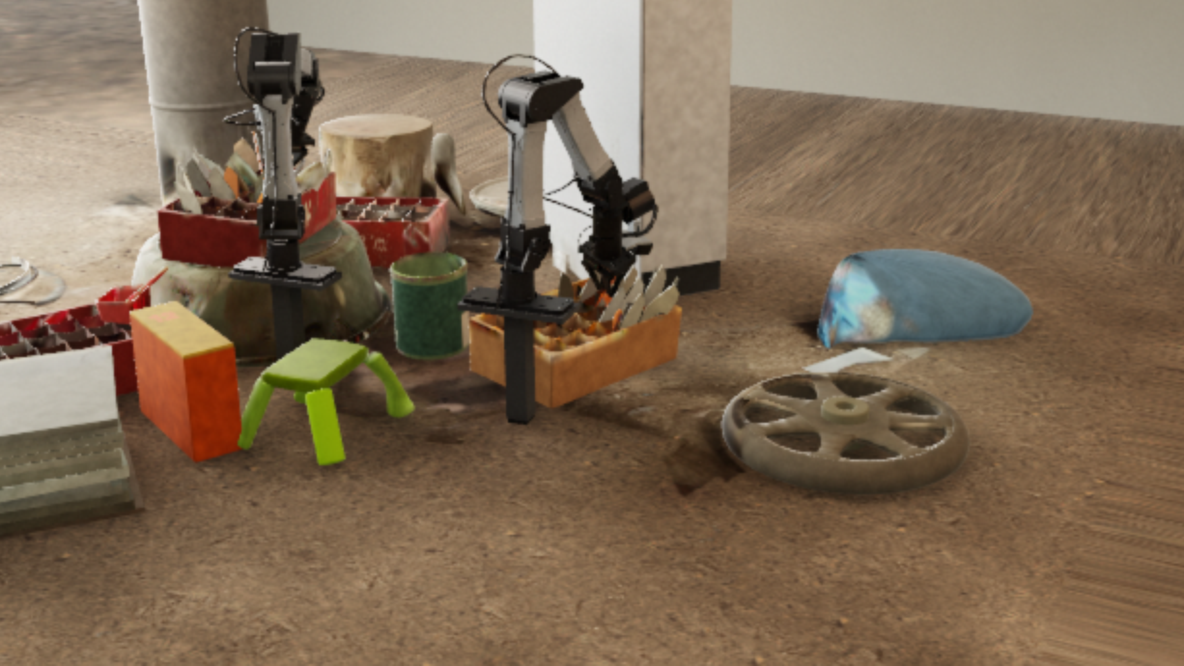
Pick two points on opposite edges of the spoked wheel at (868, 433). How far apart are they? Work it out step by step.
Physical size ≈ 42.6 cm
Edge pixels: (722, 433), (969, 433)
Size in the image = 969 - 722 = 247 px
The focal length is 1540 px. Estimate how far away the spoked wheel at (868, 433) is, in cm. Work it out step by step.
Depth = focal length * physical size / size in the image = 1540 * 42.6 / 247 = 265.6 cm
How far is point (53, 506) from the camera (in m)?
2.507
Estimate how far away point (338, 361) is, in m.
2.802
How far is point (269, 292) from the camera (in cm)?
316.2
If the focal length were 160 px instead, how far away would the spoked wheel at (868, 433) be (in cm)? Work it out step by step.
Depth = focal length * physical size / size in the image = 160 * 42.6 / 247 = 27.6 cm
